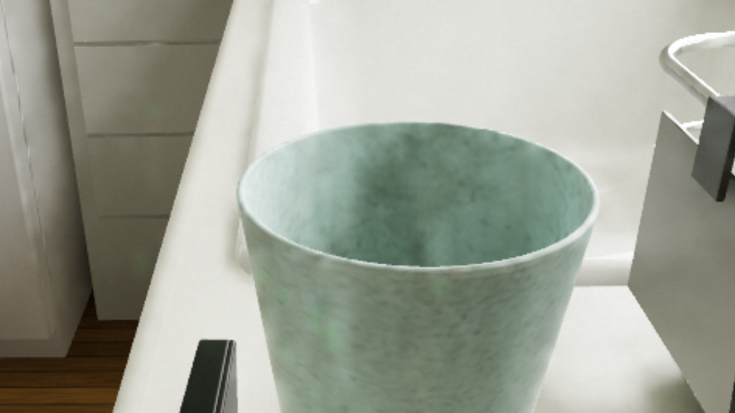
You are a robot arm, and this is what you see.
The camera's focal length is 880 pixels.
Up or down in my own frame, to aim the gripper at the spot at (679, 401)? down
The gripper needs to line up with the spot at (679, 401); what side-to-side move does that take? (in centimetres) right: 11.8 centimetres
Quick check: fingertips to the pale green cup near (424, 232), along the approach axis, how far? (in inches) 4.2 inches
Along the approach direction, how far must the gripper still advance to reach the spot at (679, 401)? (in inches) 6.4 inches
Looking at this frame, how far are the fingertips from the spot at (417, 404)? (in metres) 0.041 metres
